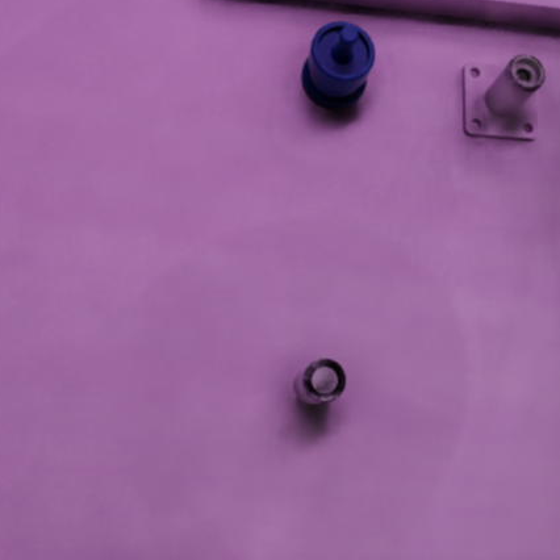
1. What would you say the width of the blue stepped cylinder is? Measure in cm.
1.2 cm
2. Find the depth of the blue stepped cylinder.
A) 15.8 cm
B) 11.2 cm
A)
